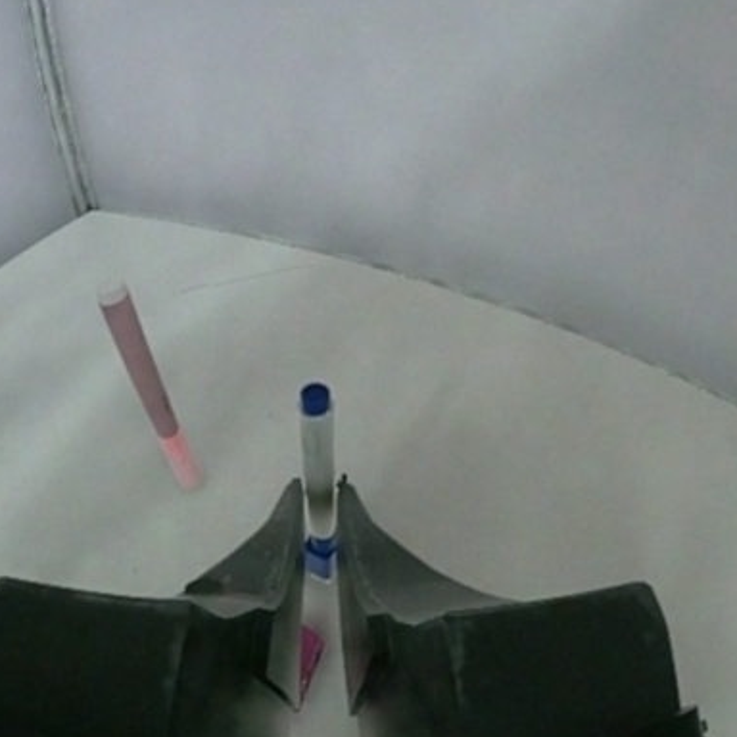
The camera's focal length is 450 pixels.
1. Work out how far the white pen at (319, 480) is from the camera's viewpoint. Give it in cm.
Approx. 12.6 cm
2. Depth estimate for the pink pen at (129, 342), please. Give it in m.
Approx. 0.146 m
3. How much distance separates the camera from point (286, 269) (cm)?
Approx. 37.0 cm
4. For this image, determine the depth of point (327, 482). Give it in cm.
Approx. 12.8 cm
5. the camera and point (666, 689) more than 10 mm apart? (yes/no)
Yes
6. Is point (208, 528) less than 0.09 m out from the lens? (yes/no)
No
